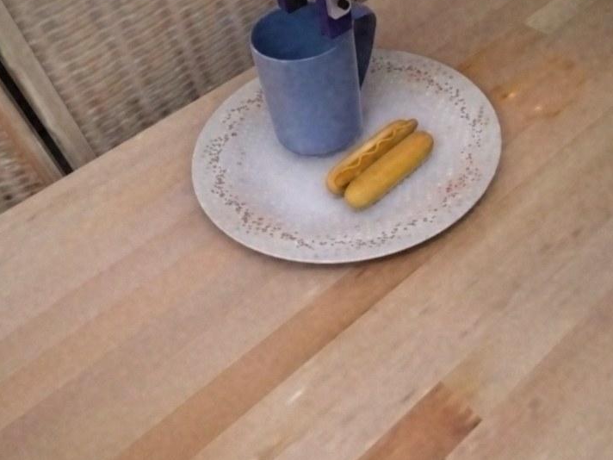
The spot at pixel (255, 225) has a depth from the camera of 44.8 centimetres.
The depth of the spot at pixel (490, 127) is 47.2 centimetres.
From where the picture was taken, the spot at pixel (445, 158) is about 47.1 centimetres away.
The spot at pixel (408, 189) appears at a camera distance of 46.1 centimetres.
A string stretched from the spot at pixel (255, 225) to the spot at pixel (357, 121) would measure 13.1 centimetres.
